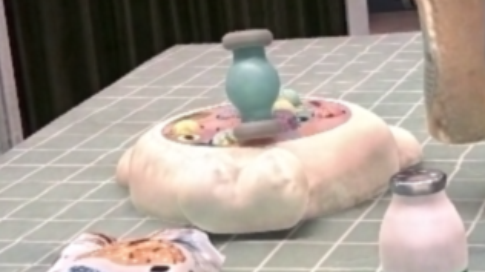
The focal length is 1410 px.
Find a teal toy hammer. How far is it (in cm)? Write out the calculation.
Pixel: (252, 79)
Edge pixels: (246, 30), (258, 138)
Apparent span = √((258 − 246)² + (138 − 30)²) = 109 px
True span ≈ 7.2 cm
Depth = focal length × true span / apparent span = 1410 × 7.2 / 109 = 93.1 cm
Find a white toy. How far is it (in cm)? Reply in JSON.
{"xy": [266, 171], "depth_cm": 89.1}
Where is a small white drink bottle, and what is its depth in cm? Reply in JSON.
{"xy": [425, 225], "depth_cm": 58.9}
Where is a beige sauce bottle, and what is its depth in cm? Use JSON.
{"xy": [475, 119], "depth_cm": 89.1}
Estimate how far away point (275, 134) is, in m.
0.950
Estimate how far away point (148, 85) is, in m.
1.429
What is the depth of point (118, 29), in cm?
170.1
